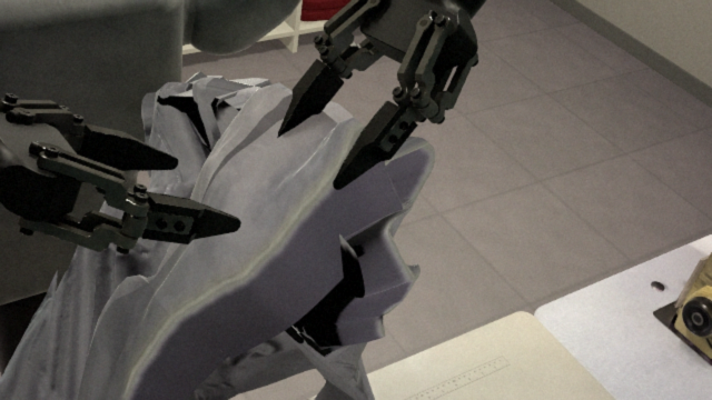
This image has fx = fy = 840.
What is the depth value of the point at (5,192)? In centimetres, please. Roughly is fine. about 39 cm
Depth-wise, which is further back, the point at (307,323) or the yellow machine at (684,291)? the yellow machine at (684,291)
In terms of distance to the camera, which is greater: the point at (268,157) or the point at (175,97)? the point at (175,97)
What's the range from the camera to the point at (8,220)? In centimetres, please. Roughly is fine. about 85 cm
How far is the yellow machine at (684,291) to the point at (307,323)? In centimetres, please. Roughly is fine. about 101 cm
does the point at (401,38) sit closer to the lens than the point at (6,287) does yes
